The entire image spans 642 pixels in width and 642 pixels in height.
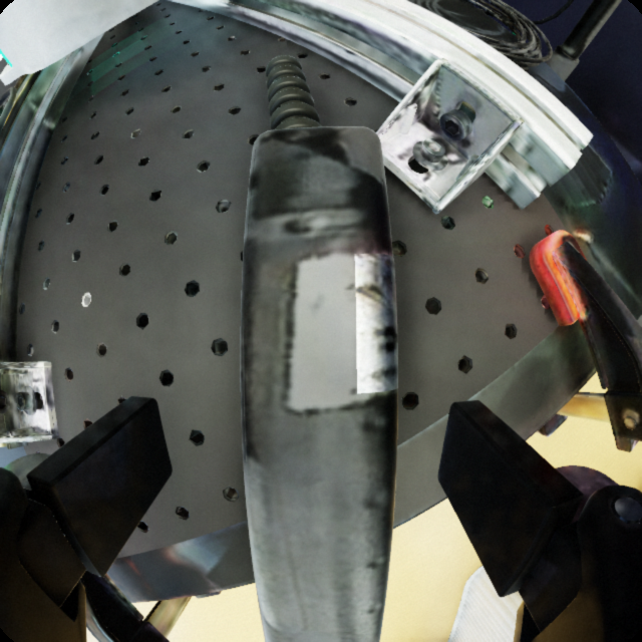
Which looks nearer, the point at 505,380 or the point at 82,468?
the point at 82,468

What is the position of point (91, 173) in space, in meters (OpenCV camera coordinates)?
(-0.124, -0.080, 0.119)

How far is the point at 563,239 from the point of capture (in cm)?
9.8

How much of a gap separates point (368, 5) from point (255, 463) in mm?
187

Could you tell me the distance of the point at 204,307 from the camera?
0.11m

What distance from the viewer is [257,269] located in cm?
8.1

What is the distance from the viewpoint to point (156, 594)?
103mm

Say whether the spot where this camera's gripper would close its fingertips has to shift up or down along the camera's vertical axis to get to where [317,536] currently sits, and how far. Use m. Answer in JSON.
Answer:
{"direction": "down", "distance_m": 0.034}

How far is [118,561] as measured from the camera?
105 millimetres

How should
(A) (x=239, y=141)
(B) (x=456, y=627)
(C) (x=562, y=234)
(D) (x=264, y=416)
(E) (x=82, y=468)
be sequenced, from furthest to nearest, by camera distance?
(B) (x=456, y=627)
(A) (x=239, y=141)
(C) (x=562, y=234)
(D) (x=264, y=416)
(E) (x=82, y=468)

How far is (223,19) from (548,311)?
27.4 cm

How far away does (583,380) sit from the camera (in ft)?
0.38

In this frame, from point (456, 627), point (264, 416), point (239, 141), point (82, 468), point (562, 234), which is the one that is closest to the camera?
point (82, 468)

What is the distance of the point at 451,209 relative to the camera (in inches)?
4.47

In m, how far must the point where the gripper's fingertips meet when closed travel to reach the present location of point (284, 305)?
0.03

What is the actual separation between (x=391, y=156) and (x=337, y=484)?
0.372 feet

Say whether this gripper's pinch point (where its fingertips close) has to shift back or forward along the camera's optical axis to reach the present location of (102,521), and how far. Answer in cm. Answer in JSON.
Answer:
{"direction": "back", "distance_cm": 3.5}

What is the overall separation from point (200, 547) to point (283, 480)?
0.09 m

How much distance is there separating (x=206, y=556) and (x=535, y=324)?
0.18 metres

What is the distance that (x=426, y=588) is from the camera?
0.604 ft

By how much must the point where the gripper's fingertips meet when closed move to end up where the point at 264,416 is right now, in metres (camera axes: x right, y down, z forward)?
(-0.010, -0.002, 0.006)

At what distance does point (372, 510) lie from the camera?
0.07m

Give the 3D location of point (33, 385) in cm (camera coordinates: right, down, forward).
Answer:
(-14.2, 3.2, 10.1)

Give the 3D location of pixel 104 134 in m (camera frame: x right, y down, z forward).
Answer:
(-0.125, -0.107, 0.122)

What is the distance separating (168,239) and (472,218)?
129 mm

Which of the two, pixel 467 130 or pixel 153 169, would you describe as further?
pixel 153 169

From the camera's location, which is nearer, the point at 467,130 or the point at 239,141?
the point at 467,130
